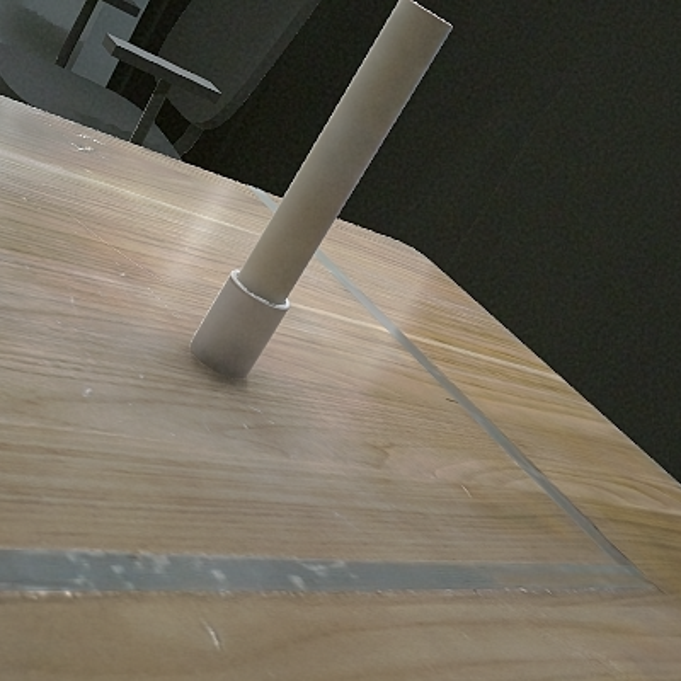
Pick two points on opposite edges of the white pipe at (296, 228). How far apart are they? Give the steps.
True size ≈ 19.4 cm
Endpoints: (212, 369), (428, 10)
Apparent size = √((428 - 212)² + (369 - 10)²) = 419 px
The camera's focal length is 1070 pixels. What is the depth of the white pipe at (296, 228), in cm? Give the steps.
Distance = focal length · true size / apparent size = 1070 · 19.4 / 419 = 49.5 cm
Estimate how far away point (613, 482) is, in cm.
72.2
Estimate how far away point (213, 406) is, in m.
0.489
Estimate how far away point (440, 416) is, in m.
0.647
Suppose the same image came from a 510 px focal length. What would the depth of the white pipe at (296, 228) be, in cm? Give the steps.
Distance = focal length · true size / apparent size = 510 · 19.4 / 419 = 23.6 cm
